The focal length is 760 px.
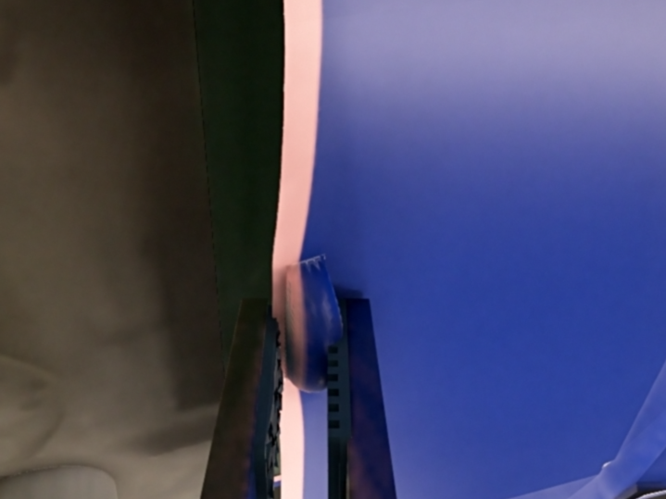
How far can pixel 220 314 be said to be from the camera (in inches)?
17.64

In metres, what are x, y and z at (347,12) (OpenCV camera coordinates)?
(0.002, -0.038, 0.121)

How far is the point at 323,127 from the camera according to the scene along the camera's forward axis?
134mm

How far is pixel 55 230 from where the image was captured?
0.354 meters

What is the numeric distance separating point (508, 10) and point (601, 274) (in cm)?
8.4

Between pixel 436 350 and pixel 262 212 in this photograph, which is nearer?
pixel 436 350

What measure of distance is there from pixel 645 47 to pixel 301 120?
0.226ft

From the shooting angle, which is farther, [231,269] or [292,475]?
[231,269]

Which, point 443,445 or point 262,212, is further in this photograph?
point 262,212

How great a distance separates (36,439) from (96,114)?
27.4cm

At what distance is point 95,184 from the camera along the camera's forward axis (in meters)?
0.340

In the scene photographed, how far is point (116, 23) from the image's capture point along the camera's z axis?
0.922ft

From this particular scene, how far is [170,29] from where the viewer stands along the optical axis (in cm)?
29.0

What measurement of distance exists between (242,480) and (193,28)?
0.213 meters

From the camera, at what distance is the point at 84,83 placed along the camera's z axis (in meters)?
0.297

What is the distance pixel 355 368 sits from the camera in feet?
0.478

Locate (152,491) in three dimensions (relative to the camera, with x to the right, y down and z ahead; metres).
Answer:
(-0.146, 0.195, 0.615)
